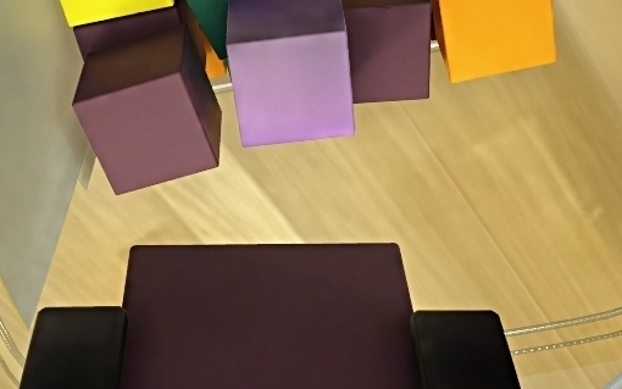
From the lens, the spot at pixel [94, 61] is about 23.9 centimetres away.
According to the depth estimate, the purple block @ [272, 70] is 22.1 centimetres from the camera.
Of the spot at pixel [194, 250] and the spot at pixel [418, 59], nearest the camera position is the spot at pixel [194, 250].
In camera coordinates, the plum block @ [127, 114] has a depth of 22.6 centimetres.
